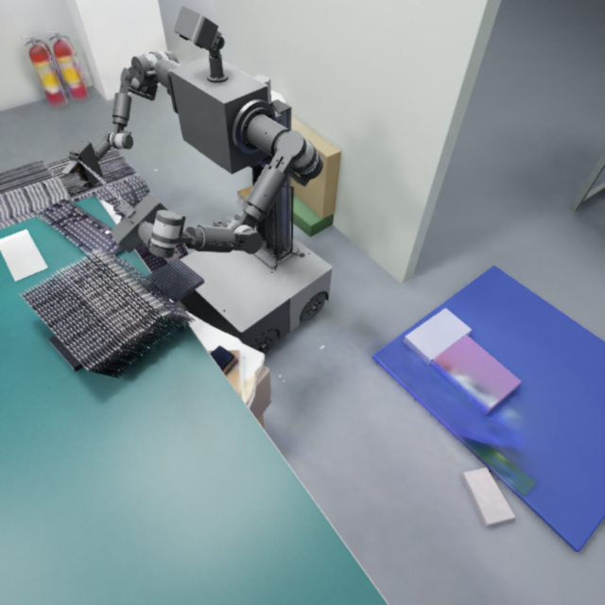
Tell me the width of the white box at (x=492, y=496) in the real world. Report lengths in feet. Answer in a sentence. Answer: To fit around the white box at (x=492, y=496), the fingers should spread 0.4ft.
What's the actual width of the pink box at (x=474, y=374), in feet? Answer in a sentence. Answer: From the image, the width of the pink box at (x=474, y=374) is estimated at 1.1ft.
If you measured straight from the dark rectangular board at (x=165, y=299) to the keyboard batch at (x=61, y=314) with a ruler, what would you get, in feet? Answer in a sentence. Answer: The distance of the dark rectangular board at (x=165, y=299) from the keyboard batch at (x=61, y=314) is about 0.9ft.
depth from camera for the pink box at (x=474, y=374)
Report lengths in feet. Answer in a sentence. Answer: The depth of the pink box at (x=474, y=374) is 6.9ft.
